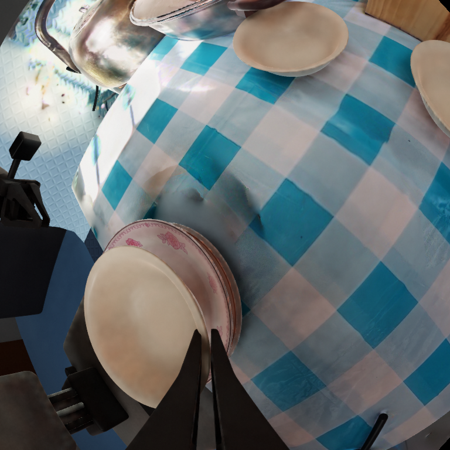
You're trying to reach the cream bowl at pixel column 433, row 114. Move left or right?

right

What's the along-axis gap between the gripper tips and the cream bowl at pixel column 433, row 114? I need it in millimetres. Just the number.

59

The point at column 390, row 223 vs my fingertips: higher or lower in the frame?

higher

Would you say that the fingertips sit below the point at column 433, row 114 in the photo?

yes

